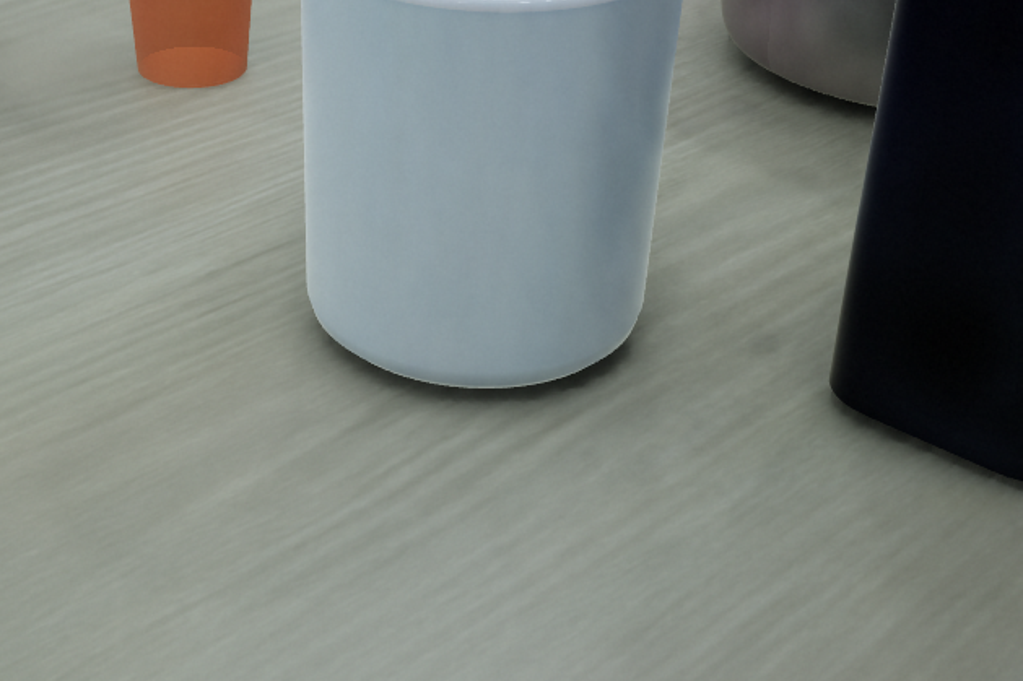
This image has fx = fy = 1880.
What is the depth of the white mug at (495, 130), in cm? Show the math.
Physical size: about 7.3 cm
Edge pixels: (304, 130), (664, 130)
Apparent size = 664 - 304 = 360 px
Depth = focal length * physical size / apparent size = 1880 * 7.3 / 360 = 38.1 cm
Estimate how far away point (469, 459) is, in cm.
36.8
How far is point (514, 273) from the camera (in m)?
0.37
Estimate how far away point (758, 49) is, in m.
0.54
